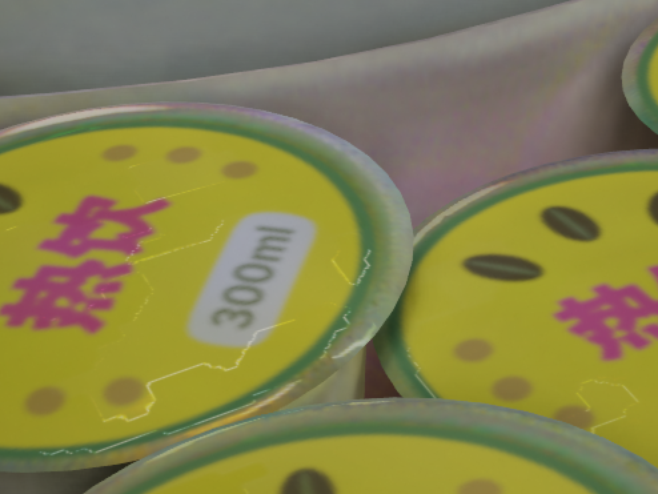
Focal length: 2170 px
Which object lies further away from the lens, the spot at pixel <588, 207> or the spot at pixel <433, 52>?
the spot at pixel <433, 52>

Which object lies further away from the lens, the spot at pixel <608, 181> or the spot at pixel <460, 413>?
the spot at pixel <608, 181>

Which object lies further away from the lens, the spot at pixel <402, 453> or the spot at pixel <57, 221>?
the spot at pixel <57, 221>

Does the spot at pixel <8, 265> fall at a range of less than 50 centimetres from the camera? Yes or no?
yes

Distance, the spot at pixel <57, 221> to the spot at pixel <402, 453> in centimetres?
7.9 centimetres

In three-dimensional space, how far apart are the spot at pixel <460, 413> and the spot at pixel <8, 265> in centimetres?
7.7 centimetres

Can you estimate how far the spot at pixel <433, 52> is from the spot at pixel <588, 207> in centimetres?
6.6 centimetres

